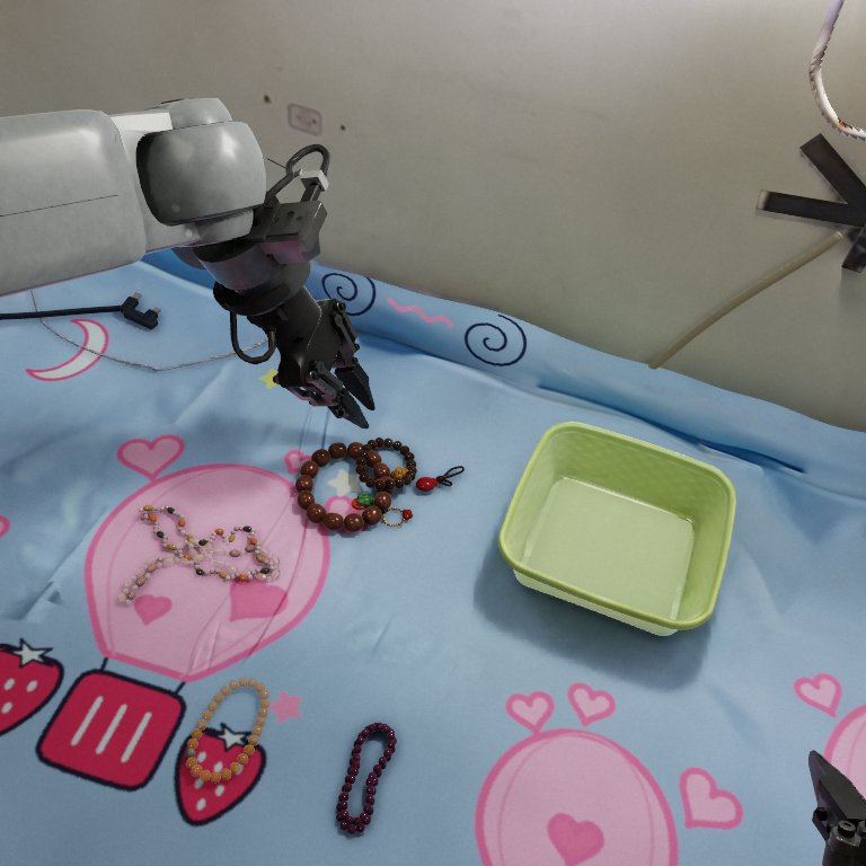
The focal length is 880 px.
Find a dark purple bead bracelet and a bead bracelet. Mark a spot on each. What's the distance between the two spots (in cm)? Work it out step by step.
Dark purple bead bracelet: at (389, 731), depth ~ 66.4 cm
Bead bracelet: at (215, 776), depth ~ 63.4 cm
Difference across the image ~ 12.6 cm
Depth difference = 66.4 - 63.4 = 3.0 cm
Distance = sqrt(difference across the image**2 + depth difference**2) = sqrt(12.6**2 + 3.0**2) = 13.0 cm
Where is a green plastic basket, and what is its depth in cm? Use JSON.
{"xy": [607, 510], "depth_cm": 83.0}
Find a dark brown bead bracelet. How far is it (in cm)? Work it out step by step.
Position in the image: (367, 447)
Edges: (356, 464), (416, 464)
Apparent size = 416 - 356 = 60 px
True size ~ 5.8 cm
Depth = focal length * true size / apparent size = 880 * 5.8 / 60 = 85.1 cm
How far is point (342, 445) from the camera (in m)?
0.846
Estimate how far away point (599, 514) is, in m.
0.825
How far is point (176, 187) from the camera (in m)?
0.581
